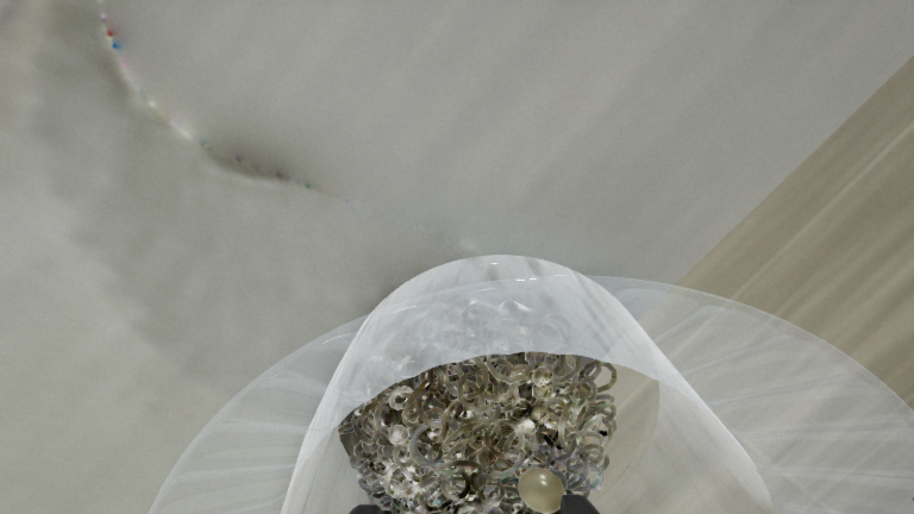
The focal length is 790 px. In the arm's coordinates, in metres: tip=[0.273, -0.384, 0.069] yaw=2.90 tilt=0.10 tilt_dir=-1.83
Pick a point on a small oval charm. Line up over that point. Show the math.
Small oval charm: at (545, 483)
Where the gripper would land: (469, 441)
Error right in the image ≈ 0.012 m
Error up in the image ≈ -0.001 m
Image right, in the arm's axes = (cos(yaw), sin(yaw)) = (cos(2.90), sin(2.90)) = (-0.971, 0.239)
Image up, in the arm's axes = (-sin(yaw), cos(yaw)) = (-0.239, -0.971)
Move = error right · image right + error up · image up = 0.012 · (-0.971, 0.239) + (-0.001) · (-0.239, -0.971) = (-0.011, 0.004) m
New position = tip + move = (0.273, -0.384) + (-0.011, 0.004) = (0.262, -0.380) m
Length of the move = √((-0.011)² + 0.004²) = 0.012 m
Lined up already (within 0.02 m)? 0.012 < 0.02, so yes
